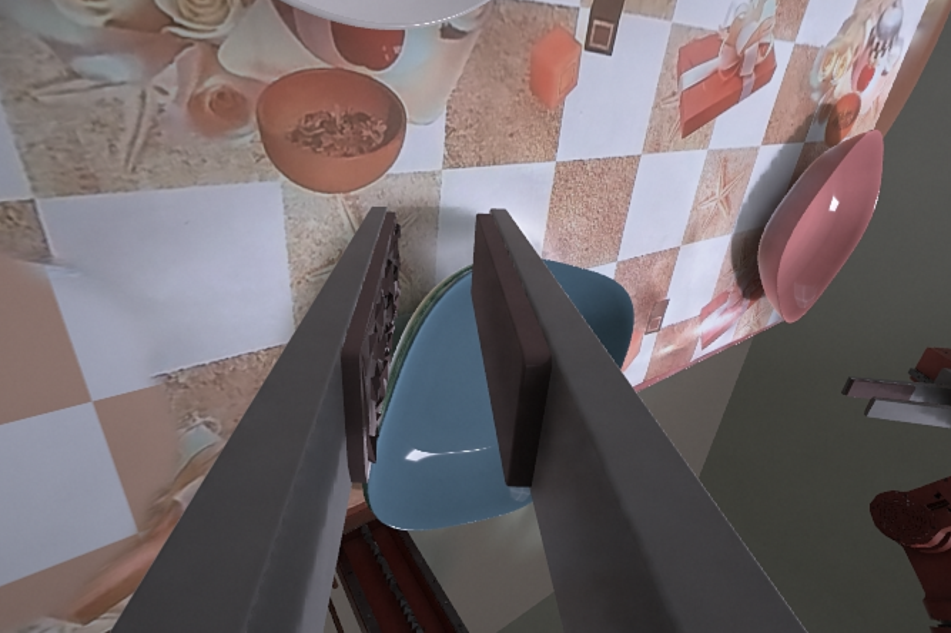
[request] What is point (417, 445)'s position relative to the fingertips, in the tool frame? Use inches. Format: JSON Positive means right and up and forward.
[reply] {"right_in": -0.3, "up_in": -5.4, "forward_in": 3.2}
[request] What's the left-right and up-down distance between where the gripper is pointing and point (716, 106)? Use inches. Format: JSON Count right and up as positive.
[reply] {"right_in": 6.8, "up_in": 0.7}
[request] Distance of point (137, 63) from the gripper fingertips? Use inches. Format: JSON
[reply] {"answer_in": 4.0}
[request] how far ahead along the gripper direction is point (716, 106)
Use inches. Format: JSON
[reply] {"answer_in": 8.0}
